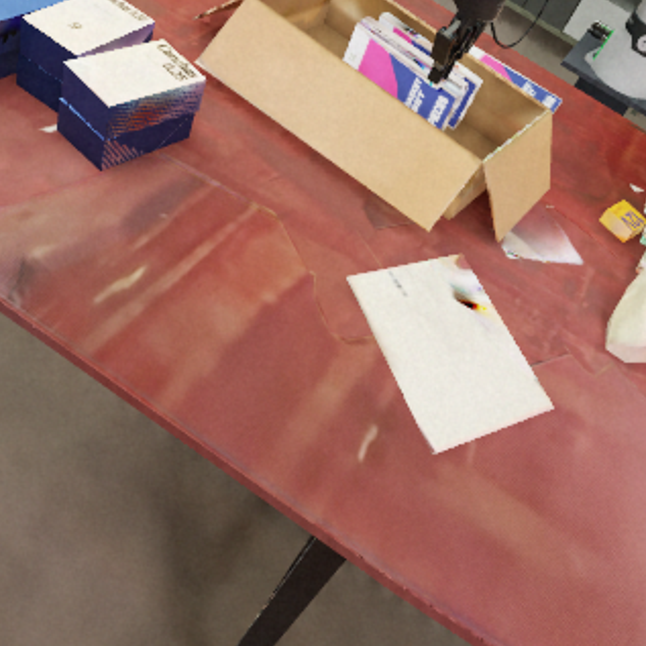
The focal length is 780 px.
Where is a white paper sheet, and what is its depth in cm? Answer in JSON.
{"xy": [459, 400], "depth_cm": 97.1}
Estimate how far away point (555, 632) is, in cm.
80.9
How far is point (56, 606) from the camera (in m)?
1.615
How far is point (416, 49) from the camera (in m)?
1.308
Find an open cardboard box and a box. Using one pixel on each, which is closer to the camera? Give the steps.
Open cardboard box: pixel (318, 19), depth ≈ 144.6 cm
Box: pixel (62, 39), depth ≈ 100.0 cm
Comparison: 100.0 < 144.6
Answer: box
